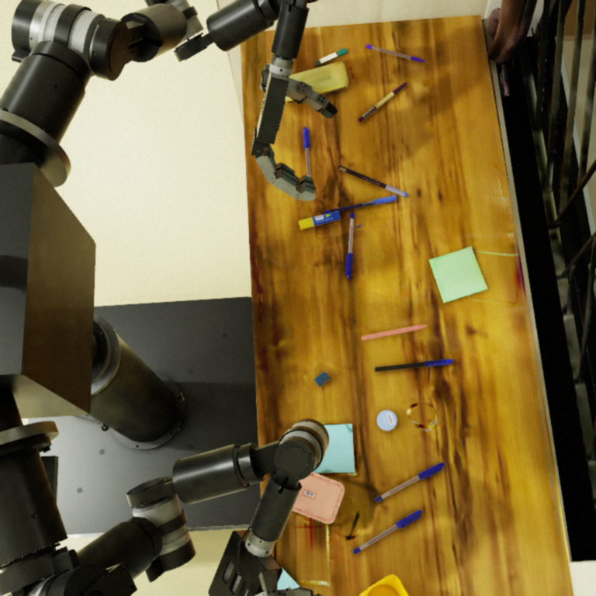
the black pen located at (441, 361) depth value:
154 centimetres
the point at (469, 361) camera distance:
154 centimetres
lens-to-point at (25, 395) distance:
107 centimetres
